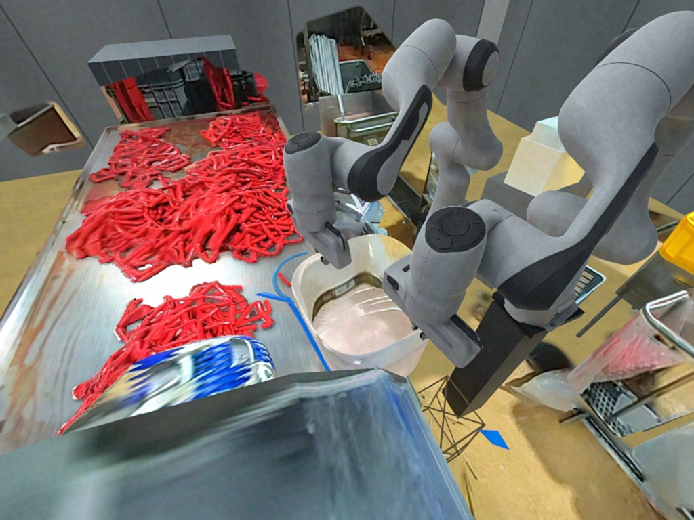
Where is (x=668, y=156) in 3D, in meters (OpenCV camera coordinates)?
(0.577, -0.187, 0.536)

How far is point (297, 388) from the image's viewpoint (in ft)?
0.869

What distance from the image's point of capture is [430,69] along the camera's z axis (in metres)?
0.602

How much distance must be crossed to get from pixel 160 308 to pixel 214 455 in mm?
857

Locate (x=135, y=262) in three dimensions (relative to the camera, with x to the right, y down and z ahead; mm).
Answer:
(-797, 9, 1126)

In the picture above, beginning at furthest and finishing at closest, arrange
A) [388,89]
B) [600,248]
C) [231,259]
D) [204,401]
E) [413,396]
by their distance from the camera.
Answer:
[231,259] → [600,248] → [388,89] → [413,396] → [204,401]

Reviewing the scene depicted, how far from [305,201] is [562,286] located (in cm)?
42.9

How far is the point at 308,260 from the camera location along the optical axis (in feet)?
2.299

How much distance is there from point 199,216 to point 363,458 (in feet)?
3.892

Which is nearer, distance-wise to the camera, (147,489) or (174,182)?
(147,489)

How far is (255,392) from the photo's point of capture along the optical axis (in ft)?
0.847

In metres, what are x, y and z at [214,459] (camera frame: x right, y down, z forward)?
(-0.098, 0.147, 0.220)

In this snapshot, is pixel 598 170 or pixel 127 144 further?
pixel 127 144

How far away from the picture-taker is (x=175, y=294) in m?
1.030

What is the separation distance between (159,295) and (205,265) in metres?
0.178

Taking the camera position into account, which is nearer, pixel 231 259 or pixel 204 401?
pixel 204 401

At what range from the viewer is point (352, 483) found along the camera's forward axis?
0.229m

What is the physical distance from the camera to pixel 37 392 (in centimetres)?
80.7

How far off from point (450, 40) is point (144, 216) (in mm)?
1237

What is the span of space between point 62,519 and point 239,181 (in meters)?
1.401

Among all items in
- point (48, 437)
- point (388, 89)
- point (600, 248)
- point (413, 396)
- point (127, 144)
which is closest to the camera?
point (413, 396)

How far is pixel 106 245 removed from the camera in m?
1.176

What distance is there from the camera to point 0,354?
887mm
